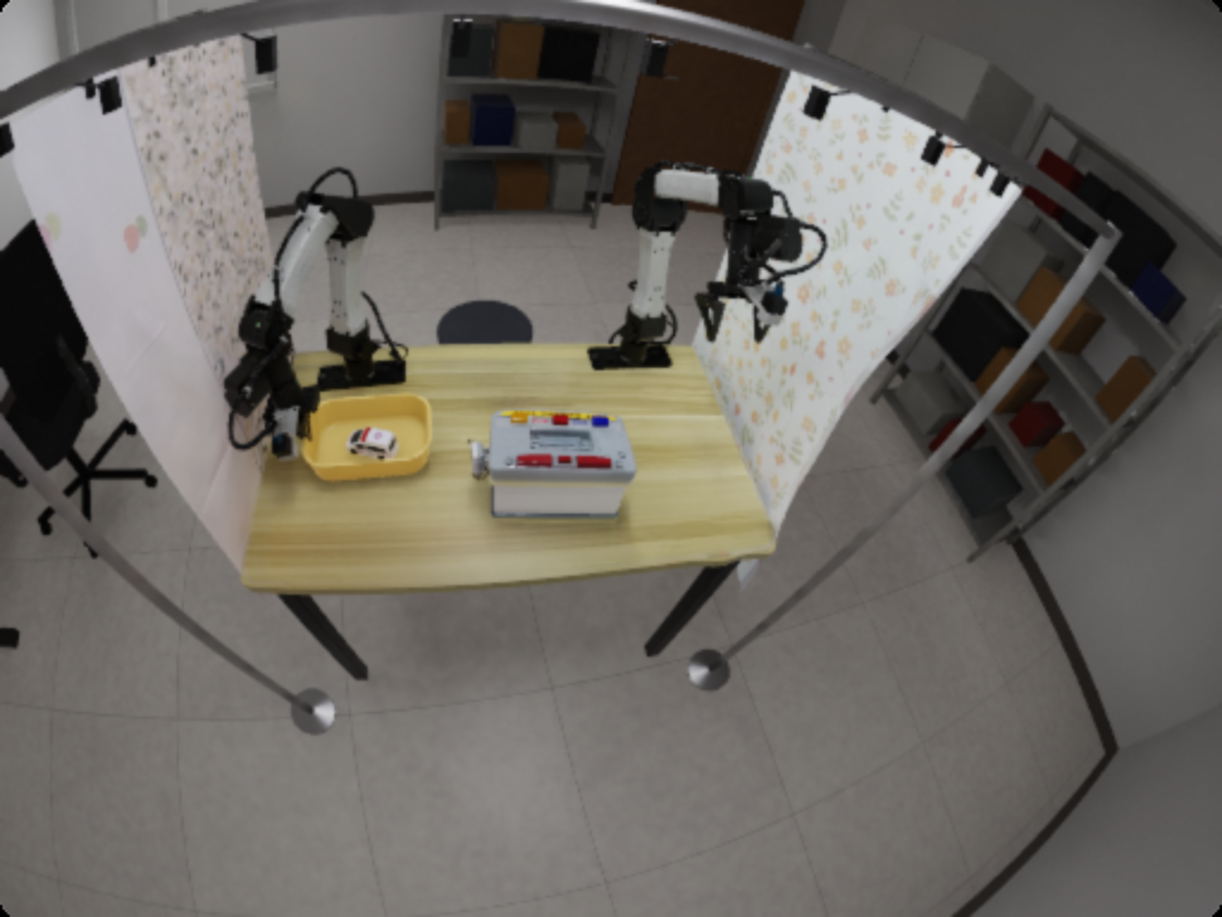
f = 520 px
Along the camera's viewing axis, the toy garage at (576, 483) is 0.821 m out.
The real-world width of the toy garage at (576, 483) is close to 0.233 m.
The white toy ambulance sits 0.886 m from the camera.
